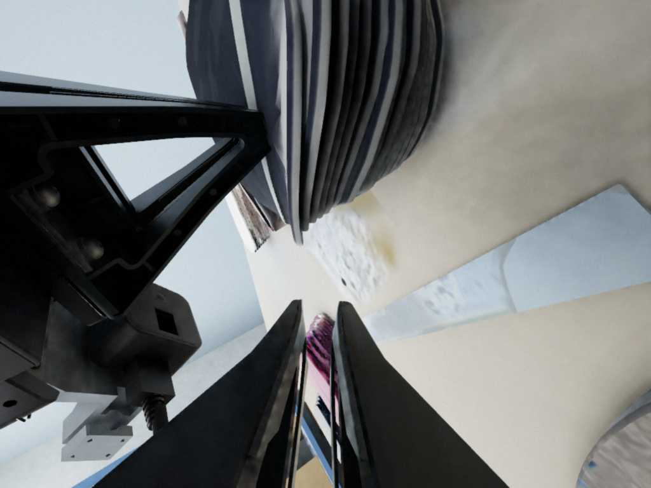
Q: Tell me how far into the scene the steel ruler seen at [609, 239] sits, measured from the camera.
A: 8.2 cm.
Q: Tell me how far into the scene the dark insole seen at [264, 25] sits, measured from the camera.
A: 8.9 cm.
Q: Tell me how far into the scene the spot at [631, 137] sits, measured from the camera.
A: 7.1 cm.
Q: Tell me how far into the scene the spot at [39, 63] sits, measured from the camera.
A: 97.1 cm.
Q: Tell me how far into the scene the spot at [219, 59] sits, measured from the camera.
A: 11.9 cm.
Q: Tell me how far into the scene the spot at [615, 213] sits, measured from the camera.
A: 7.9 cm.
